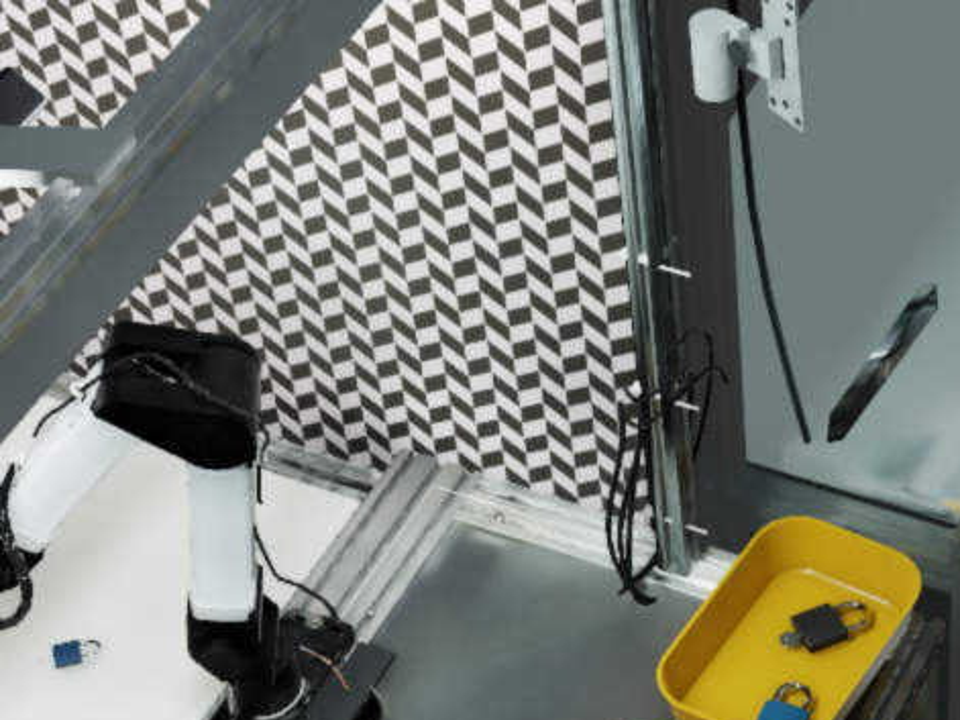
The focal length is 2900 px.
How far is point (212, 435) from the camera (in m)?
2.242
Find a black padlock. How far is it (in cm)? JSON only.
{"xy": [814, 627], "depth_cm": 254.0}
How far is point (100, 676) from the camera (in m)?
2.584
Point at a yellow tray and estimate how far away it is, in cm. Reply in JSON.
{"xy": [712, 651], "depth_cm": 253.6}
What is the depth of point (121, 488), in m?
2.740
